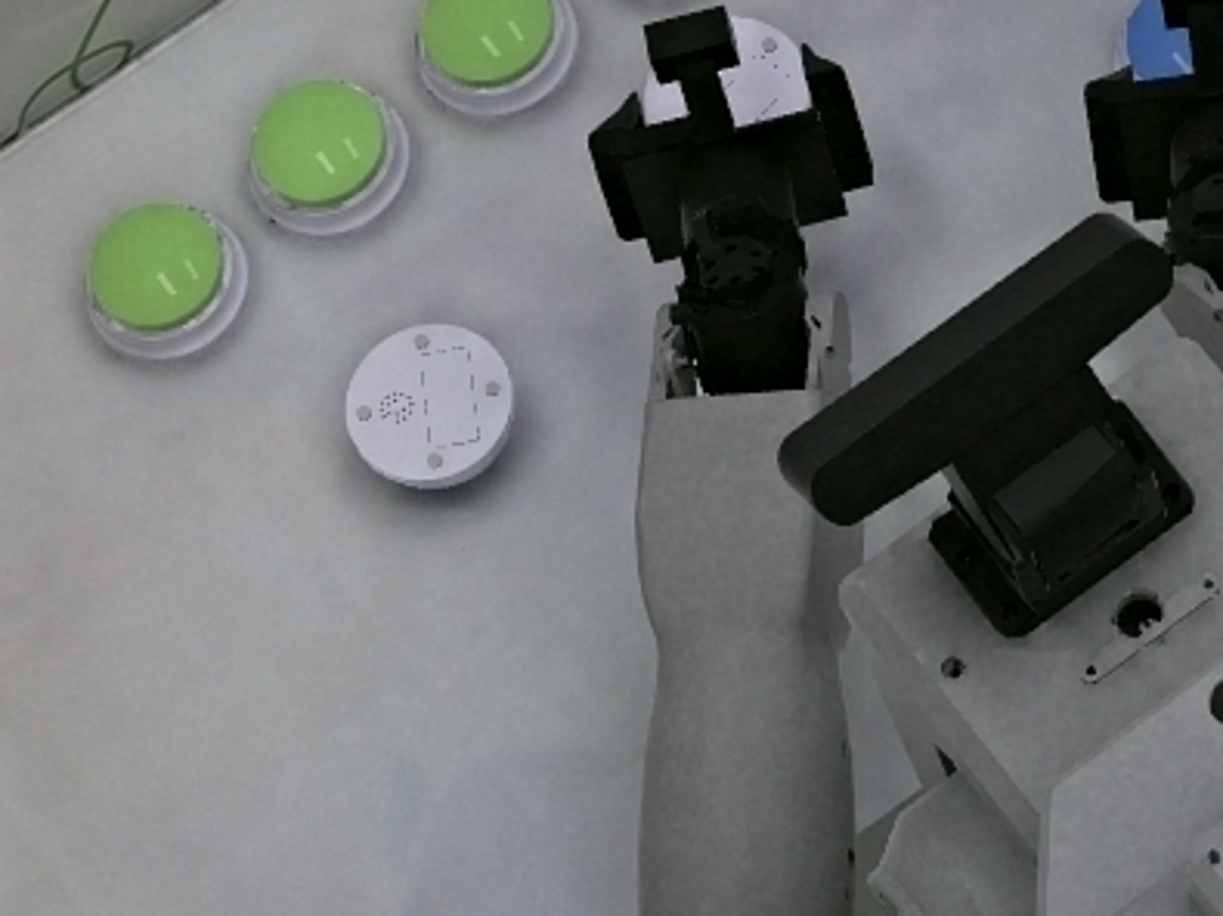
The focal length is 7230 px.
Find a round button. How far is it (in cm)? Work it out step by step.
Location: (456, 422)
Endpoints: (346, 406), (513, 406)
Size in the image = 513 - 346 = 167 px
True size ≈ 8.7 cm
Distance = focal length * true size / size in the image = 7230 * 8.7 / 167 = 376.7 cm
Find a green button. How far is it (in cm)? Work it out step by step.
Location: (326, 159)
Endpoints: (247, 160), (411, 160)
Size in the image = 411 - 247 = 164 px
True size ≈ 8.6 cm
Distance = focal length * true size / size in the image = 7230 * 8.6 / 164 = 379.1 cm
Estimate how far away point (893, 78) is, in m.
3.83
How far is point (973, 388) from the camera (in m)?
2.90
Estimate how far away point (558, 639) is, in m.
3.71
